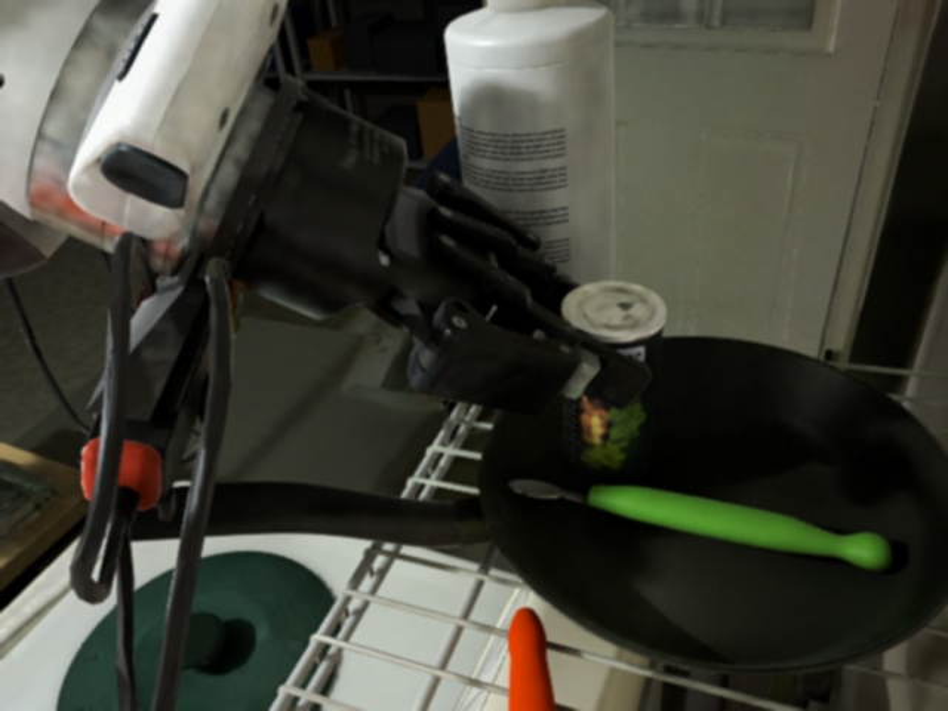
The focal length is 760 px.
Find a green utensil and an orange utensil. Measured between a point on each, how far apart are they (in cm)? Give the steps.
Green utensil: pixel (849, 548), depth ≈ 31.0 cm
Orange utensil: pixel (531, 680), depth ≈ 28.8 cm
Gap across the image ≈ 13.9 cm
Depth gap = 31.0 - 28.8 = 2.2 cm
Distance = sqrt(gap across the image^2 + depth gap^2) = sqrt(13.9^2 + 2.2^2) = 14.1 cm
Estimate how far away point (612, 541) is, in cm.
35.2
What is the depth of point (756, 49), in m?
1.38
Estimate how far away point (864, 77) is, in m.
1.32
